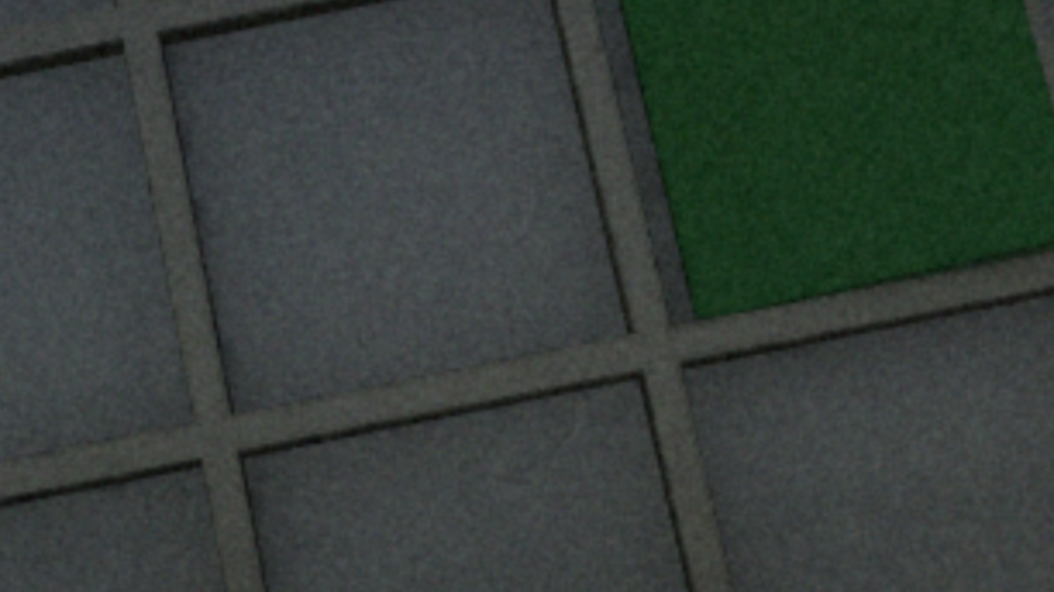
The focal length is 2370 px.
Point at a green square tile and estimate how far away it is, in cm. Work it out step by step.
Location: (873, 39)
Edges: (654, 148), (1040, 56)
Apparent size = sqrt((1040 - 654)^2 + (148 - 56)^2) = 397 px
Actual size: about 2.6 cm
Distance = focal length * actual size / apparent size = 2370 * 2.6 / 397 = 15.5 cm
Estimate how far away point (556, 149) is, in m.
0.163
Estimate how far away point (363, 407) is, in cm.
15.7
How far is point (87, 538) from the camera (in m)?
0.158
